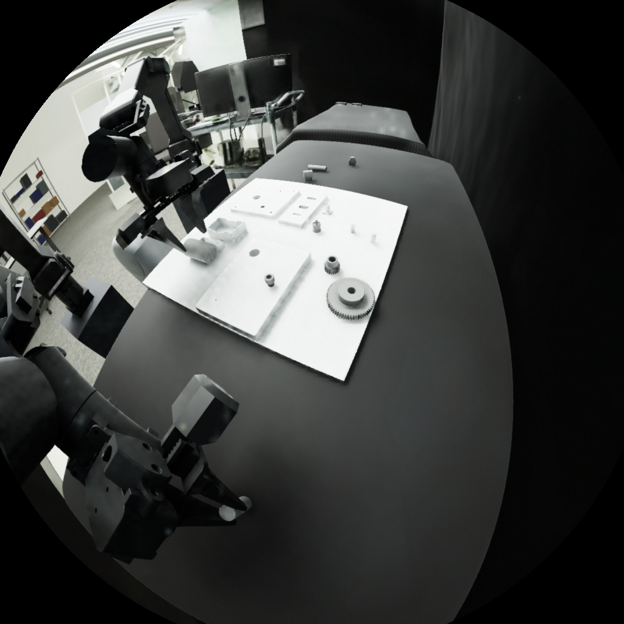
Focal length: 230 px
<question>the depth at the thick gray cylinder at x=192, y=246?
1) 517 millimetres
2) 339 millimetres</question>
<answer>2</answer>
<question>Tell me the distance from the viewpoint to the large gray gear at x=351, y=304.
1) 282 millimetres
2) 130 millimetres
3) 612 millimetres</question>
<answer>1</answer>
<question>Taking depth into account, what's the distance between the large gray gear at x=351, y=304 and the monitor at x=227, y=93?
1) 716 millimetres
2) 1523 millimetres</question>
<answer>2</answer>
